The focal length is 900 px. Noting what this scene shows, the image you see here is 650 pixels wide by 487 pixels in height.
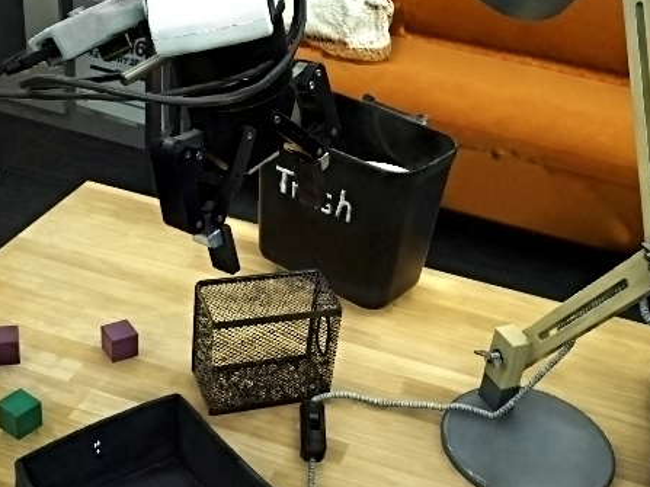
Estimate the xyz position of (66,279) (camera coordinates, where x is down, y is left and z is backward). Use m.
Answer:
(0.037, 0.261, -0.907)

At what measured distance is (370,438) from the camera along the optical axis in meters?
0.76

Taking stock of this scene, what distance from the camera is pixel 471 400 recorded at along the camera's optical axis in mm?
801

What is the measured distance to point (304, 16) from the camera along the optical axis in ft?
1.90

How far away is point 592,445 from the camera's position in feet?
2.51

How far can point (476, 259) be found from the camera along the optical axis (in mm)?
2476

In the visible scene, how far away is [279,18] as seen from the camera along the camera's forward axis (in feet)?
1.82

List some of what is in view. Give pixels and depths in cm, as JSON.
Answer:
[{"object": "dark mesh basket", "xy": [199, 364], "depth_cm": 76.9}, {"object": "black lamp cable switch", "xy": [313, 442], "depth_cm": 72.1}, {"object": "crumpled cloth", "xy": [348, 29], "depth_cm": 251.7}]

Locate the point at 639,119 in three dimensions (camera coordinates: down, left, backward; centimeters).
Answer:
(-8.2, -20.9, -60.6)

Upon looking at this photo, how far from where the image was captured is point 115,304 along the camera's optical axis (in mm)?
880

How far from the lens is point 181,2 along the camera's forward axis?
482mm
